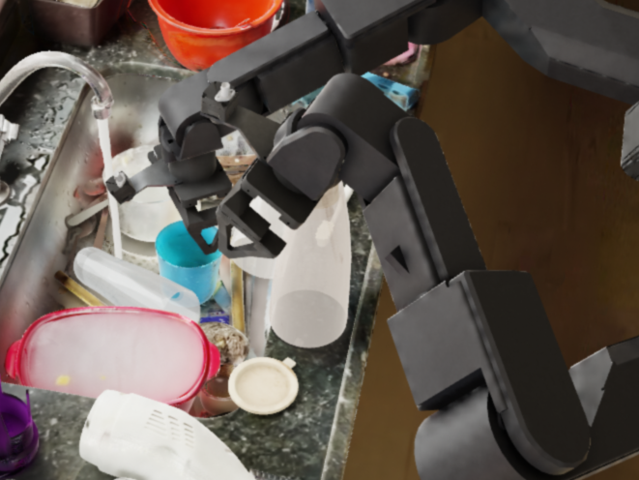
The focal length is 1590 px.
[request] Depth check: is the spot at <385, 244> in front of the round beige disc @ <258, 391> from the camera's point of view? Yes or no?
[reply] Yes.
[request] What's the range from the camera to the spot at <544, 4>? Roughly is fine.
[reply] About 1.8 m.
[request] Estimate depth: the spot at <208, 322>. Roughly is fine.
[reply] About 2.0 m.
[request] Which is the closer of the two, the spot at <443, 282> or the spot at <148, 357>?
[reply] The spot at <443, 282>.
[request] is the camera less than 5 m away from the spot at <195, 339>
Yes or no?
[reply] Yes.
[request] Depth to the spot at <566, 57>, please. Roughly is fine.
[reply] About 1.8 m.
